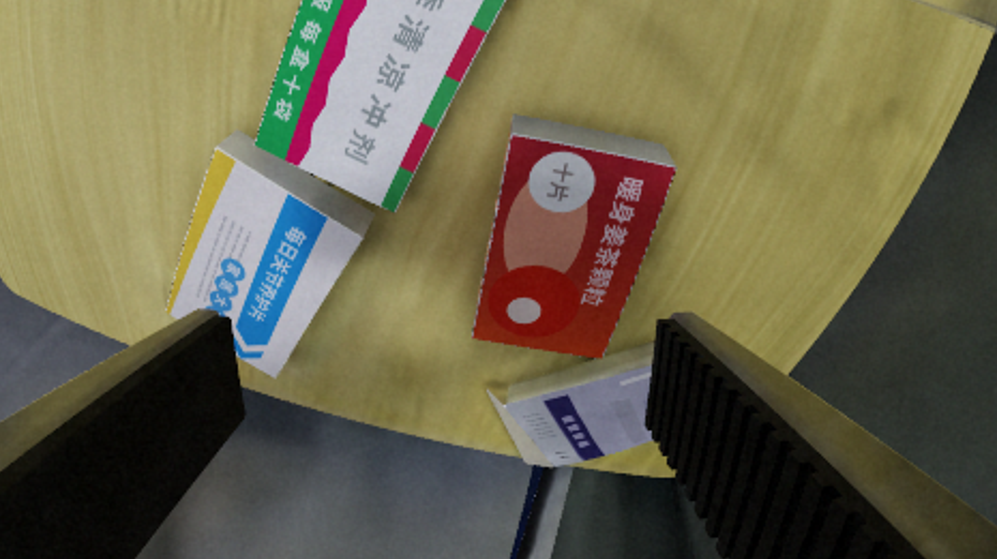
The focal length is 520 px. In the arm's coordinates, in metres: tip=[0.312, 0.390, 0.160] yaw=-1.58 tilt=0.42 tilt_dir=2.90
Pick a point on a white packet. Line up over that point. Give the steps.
White packet: at (603, 412)
Going straight down, the gripper lands at: (493, 109)
Error right in the image ≈ 0.067 m
Error up in the image ≈ -0.160 m
Image right, in the arm's axes = (cos(yaw), sin(yaw)) = (cos(-1.58), sin(-1.58)) = (-0.009, -1.000)
Image up, in the arm's axes = (-sin(yaw), cos(yaw)) = (1.000, -0.009)
Move = error right × image right + error up × image up = 0.067 × (-0.009, -1.000) + (-0.160) × (1.000, -0.009) = (-0.161, -0.066) m
New position = tip + move = (0.312, 0.390) + (-0.161, -0.066) = (0.151, 0.324) m
Length of the move = √((-0.161)² + (-0.066)²) = 0.174 m
Lined up before moving (within 0.02 m)? 0.174 ≥ 0.02, so no
